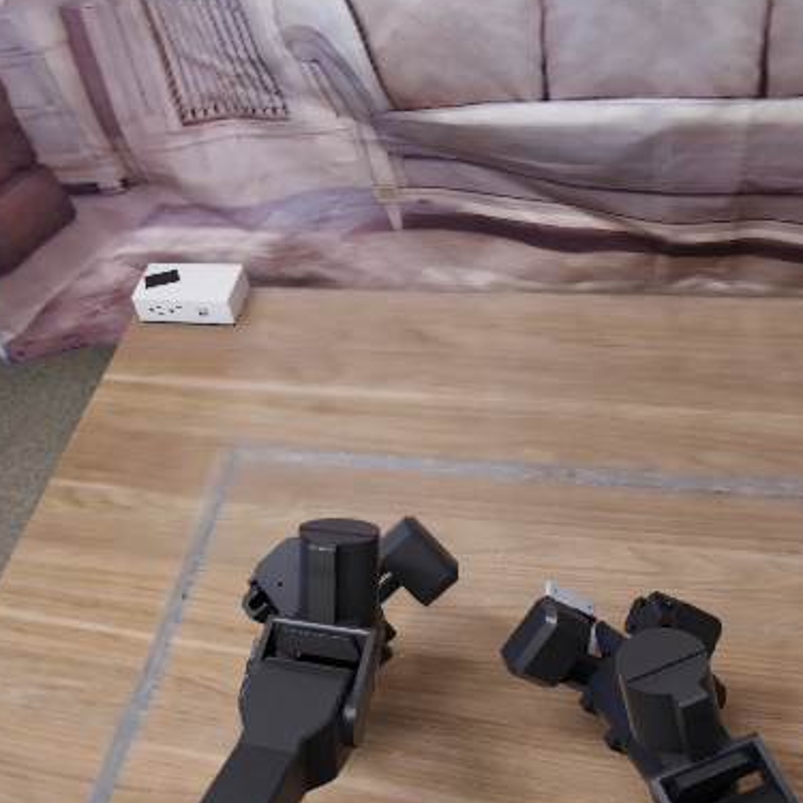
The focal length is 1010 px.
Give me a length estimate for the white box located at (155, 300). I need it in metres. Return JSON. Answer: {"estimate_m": 0.15}
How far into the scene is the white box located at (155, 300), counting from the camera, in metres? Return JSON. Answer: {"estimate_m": 1.33}
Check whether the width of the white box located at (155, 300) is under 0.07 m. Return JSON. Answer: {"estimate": false}
